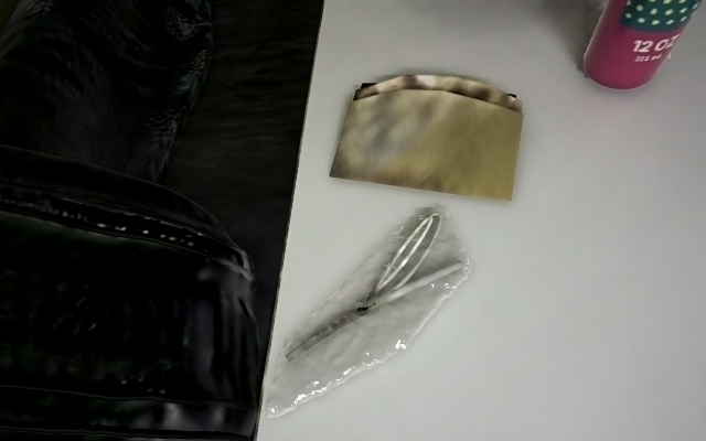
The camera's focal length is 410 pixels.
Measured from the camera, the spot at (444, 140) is 379mm away.
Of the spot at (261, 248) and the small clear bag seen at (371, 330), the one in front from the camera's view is the small clear bag seen at (371, 330).
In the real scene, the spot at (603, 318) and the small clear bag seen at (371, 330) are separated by 165mm, point to point.
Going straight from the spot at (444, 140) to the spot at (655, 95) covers 206mm.
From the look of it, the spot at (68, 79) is 626mm from the camera.
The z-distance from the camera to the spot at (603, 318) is 294mm.
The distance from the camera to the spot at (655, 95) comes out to 389mm.
